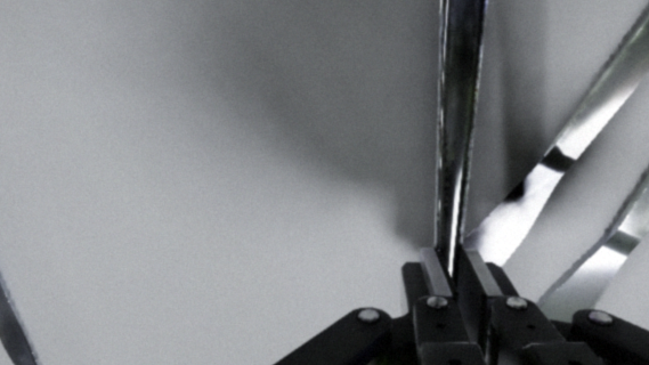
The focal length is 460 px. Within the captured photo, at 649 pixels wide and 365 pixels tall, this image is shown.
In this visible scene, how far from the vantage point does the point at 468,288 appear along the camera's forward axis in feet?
0.457

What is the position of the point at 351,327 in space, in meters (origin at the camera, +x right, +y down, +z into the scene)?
(0.007, 0.035, 0.108)

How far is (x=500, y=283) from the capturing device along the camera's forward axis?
0.138 metres

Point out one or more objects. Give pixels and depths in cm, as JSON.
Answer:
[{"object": "silver knife", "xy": [599, 105], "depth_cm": 14.1}]

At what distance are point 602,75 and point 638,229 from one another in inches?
2.17

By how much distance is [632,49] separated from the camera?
0.438 feet

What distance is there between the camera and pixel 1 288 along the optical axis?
249mm

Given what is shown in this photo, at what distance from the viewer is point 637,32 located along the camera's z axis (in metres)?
0.133

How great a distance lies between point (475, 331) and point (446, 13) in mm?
94

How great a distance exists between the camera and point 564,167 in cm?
15.1

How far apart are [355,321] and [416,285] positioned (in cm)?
3.5

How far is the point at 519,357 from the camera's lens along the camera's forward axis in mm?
97

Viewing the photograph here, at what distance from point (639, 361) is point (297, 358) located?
0.074 metres

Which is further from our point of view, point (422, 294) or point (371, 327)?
point (422, 294)

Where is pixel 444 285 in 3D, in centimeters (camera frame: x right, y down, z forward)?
(3.5, 3.0, 13.0)

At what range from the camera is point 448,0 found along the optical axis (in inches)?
5.24
